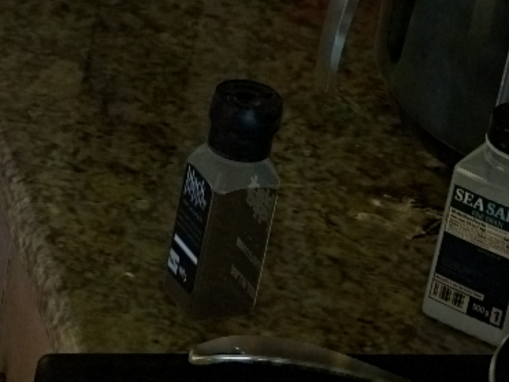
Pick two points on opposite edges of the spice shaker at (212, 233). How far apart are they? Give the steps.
Actual span ≈ 6.9 cm
Endpoints: (173, 226), (266, 244)
Apparent span = sqrt((266 - 173)^2 + (244 - 226)^2) = 95 px
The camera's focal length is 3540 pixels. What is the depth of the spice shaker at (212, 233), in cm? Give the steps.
Depth = focal length * actual span / apparent span = 3540 * 6.9 / 95 = 257.1 cm
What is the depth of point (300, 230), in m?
2.696
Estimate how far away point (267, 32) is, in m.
2.993
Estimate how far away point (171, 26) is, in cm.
296.6
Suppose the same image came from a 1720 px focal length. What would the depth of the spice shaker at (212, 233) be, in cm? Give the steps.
Depth = focal length * actual span / apparent span = 1720 * 6.9 / 95 = 124.9 cm
